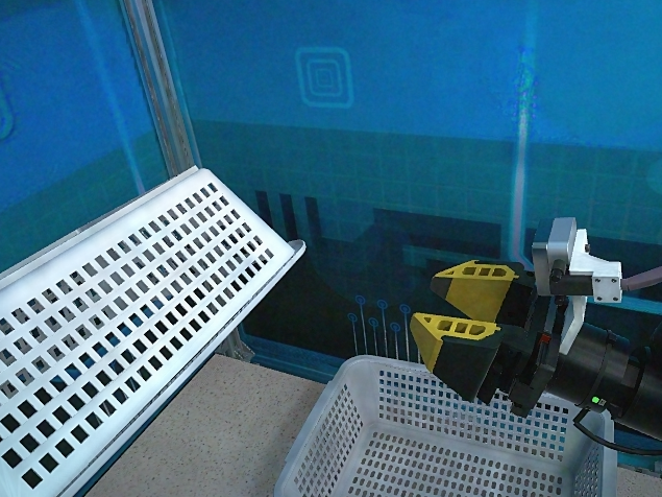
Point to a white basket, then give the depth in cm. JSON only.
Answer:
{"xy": [131, 218], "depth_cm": 40.9}

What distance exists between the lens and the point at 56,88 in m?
0.73

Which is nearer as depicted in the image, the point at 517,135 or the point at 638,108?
the point at 638,108

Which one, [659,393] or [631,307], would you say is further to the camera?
[631,307]

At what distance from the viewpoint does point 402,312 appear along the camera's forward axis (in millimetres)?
893

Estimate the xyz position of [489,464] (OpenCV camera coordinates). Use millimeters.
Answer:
(211, 287, 788)

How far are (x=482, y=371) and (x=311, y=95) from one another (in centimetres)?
47.8

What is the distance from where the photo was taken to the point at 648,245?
669 mm

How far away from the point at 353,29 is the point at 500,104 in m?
0.19

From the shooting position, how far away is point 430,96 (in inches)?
27.35

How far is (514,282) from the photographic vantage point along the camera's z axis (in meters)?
0.44

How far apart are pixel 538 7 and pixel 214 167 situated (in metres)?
0.52

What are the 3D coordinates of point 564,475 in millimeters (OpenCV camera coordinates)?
(297, 289, 753)

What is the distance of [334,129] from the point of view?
77.9 centimetres

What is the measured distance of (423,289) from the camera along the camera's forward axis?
2.794 feet

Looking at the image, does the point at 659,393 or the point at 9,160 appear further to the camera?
the point at 9,160

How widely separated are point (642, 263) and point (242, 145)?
0.55 m

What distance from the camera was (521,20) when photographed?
607mm
